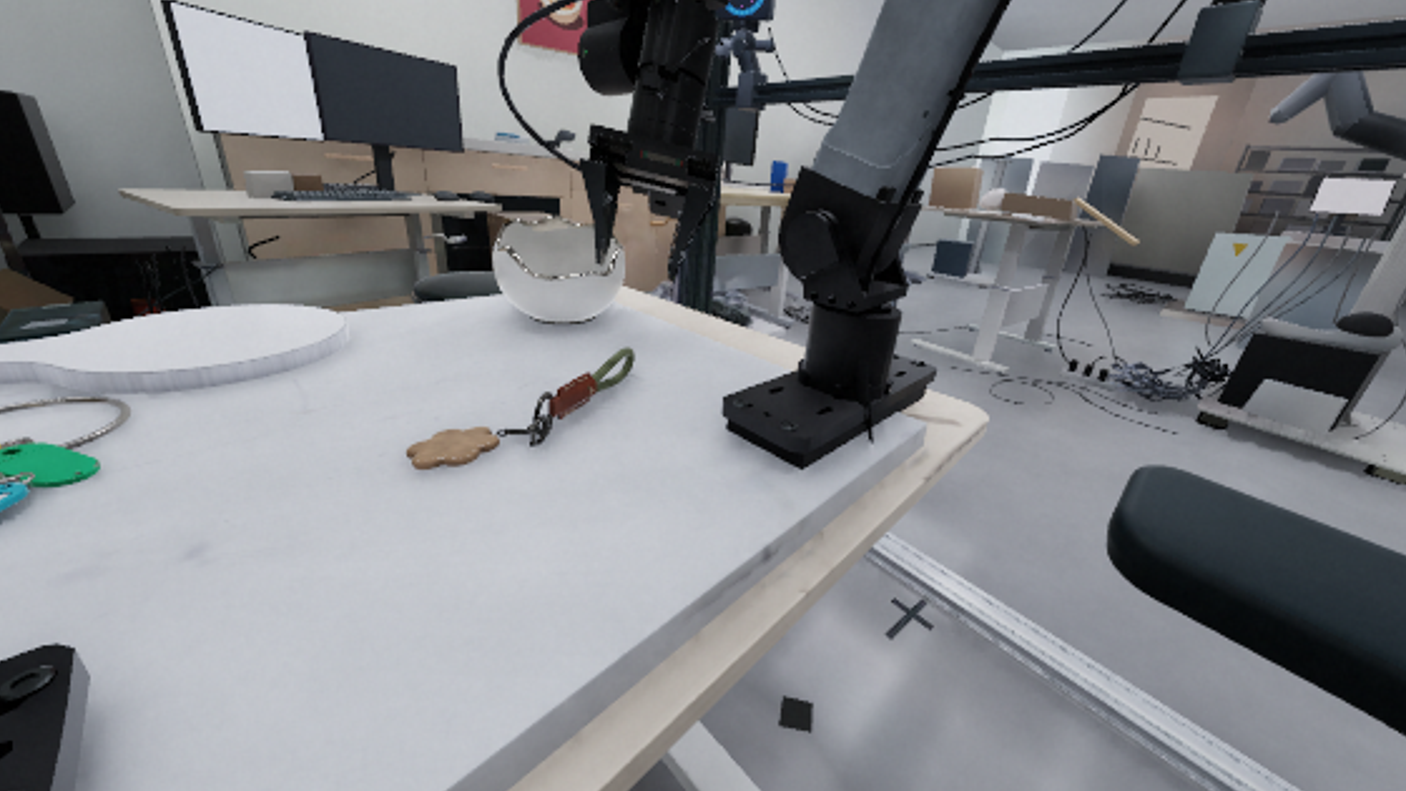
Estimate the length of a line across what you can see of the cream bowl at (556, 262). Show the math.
Real span ≈ 12.6 cm
Edge pixels: (494, 269), (624, 269)
Span in pixels = 624 − 494 = 130 px
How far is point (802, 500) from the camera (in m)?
0.27
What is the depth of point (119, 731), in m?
0.14
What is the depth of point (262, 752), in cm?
13.8
